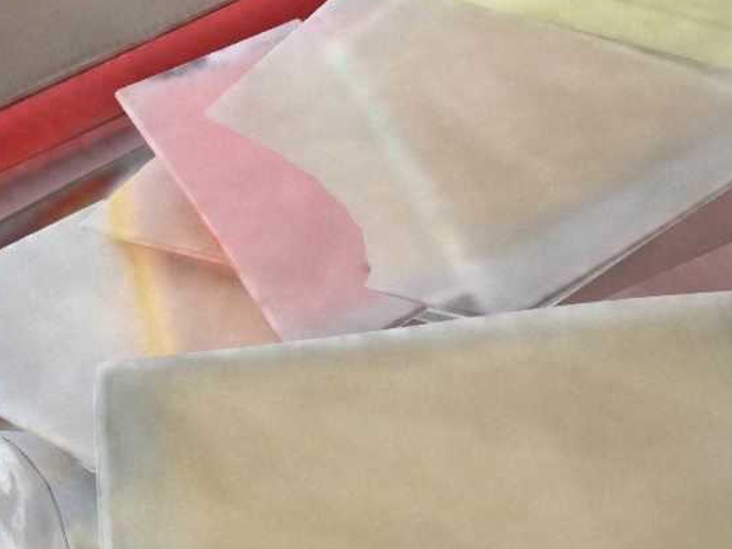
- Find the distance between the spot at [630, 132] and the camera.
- About 0.918m.
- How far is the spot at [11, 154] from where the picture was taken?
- About 0.953m.
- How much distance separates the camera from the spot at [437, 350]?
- About 0.873m.
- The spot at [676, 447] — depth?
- About 0.860m.
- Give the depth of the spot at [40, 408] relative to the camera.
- About 0.921m.
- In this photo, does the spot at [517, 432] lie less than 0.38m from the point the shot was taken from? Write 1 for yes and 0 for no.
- 0
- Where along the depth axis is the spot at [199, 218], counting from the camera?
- About 0.920m.
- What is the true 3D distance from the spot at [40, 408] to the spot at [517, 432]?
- About 0.128m.
